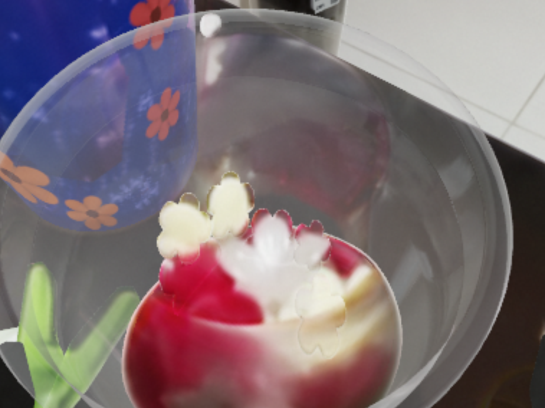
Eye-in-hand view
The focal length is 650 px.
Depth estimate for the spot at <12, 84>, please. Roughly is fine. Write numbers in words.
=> Thirteen centimetres.
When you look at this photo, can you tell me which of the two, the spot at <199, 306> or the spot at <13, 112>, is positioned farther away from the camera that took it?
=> The spot at <13, 112>.
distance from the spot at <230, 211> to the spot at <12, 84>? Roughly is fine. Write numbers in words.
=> Five centimetres.
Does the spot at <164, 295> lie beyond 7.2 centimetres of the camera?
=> Yes.
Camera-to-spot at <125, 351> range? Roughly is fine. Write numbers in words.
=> Twelve centimetres.
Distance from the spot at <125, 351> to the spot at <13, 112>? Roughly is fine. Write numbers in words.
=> Six centimetres.
